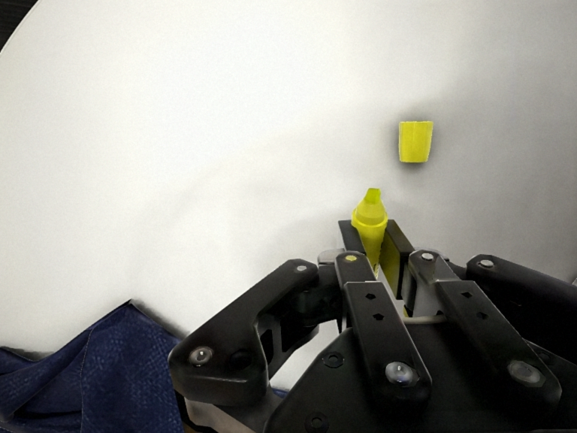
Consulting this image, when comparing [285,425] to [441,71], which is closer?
[285,425]

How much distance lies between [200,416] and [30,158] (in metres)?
0.22

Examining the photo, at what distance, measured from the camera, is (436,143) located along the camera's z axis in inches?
8.77

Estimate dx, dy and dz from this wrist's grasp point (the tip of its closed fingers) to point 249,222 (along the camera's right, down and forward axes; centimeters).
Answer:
(-6.4, -0.7, 6.5)

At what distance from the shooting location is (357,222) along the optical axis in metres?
0.15

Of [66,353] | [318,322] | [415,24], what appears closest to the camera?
[318,322]

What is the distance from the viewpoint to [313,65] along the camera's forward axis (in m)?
0.21

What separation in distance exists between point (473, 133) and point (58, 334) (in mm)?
326

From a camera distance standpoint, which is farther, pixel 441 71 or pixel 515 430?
pixel 441 71

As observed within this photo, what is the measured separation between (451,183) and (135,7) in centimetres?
22.2

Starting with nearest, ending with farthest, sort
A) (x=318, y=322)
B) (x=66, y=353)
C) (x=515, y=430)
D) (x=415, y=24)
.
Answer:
(x=515, y=430) → (x=318, y=322) → (x=415, y=24) → (x=66, y=353)

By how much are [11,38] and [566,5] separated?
0.33 meters

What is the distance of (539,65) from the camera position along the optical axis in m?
0.21

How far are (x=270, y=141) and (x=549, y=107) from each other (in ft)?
0.57

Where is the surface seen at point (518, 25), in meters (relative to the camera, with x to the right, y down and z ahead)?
(0.135, -0.112, 0.204)

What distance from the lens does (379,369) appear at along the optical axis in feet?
0.24

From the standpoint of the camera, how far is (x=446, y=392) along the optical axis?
0.07 meters

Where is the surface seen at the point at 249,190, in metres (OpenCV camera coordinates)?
(-0.026, -0.017, 0.231)

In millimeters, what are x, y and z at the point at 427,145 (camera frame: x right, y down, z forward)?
(82, -42, 206)

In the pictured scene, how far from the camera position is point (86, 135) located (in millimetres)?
221

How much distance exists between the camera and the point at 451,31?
205mm

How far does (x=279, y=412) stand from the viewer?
73 mm

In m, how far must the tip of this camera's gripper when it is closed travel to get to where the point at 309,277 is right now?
0.06

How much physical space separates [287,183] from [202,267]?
0.09 meters

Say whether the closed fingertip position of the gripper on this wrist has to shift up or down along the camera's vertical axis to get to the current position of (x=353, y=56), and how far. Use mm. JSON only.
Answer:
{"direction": "up", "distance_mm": 107}

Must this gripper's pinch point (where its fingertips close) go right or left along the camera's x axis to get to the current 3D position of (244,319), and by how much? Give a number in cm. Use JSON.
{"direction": "left", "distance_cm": 5.0}

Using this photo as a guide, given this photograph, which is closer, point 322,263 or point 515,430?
point 515,430
